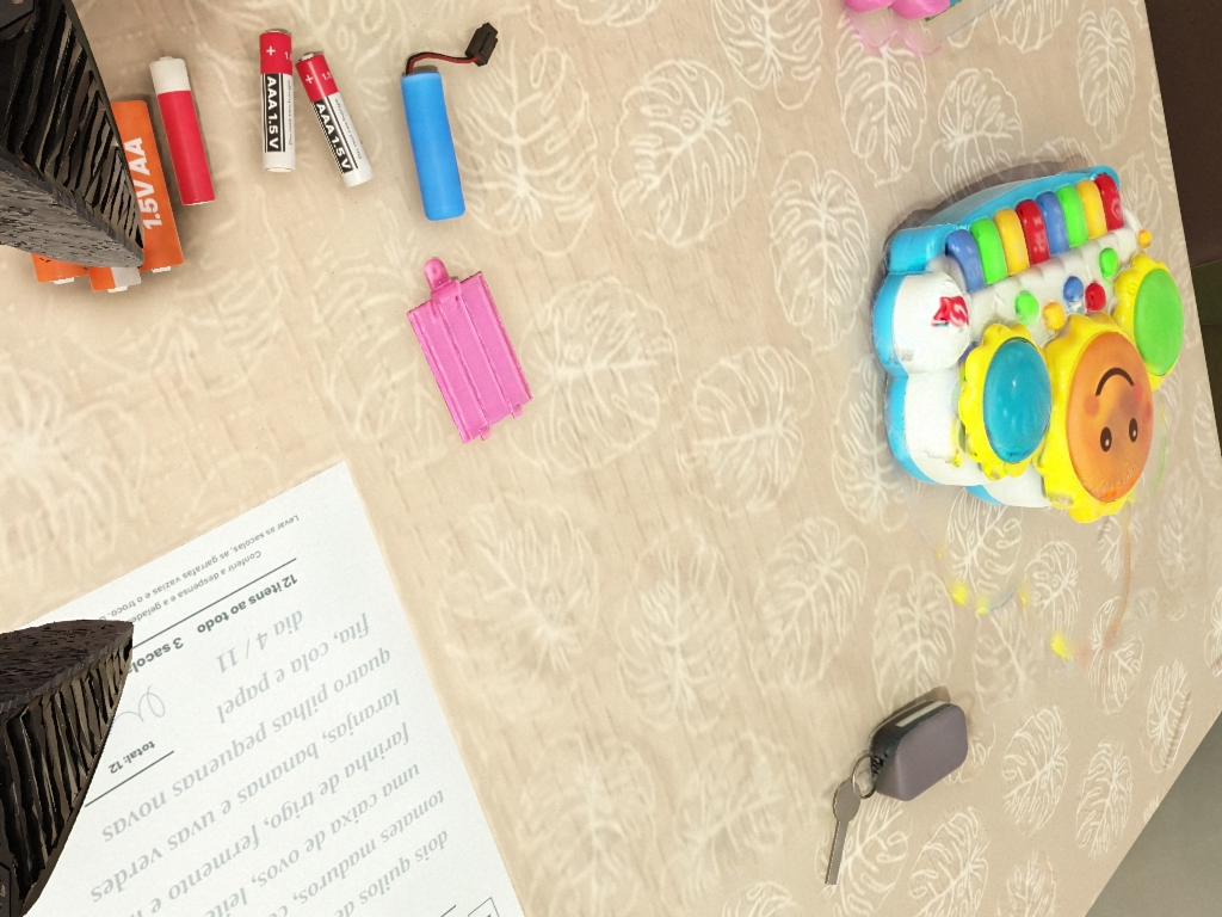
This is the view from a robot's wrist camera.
Measured from the camera, the pink plastic slab located at (487, 370) is 468 millimeters away.
Measured end to end, the pink plastic slab located at (487, 370) is approximately 67 millimeters.
Along the camera's viewing axis, the colourful toy piano located at (987, 394) is 600 millimeters out.
From the lens, the blue battery pack located at (443, 207) is about 437 millimeters away.
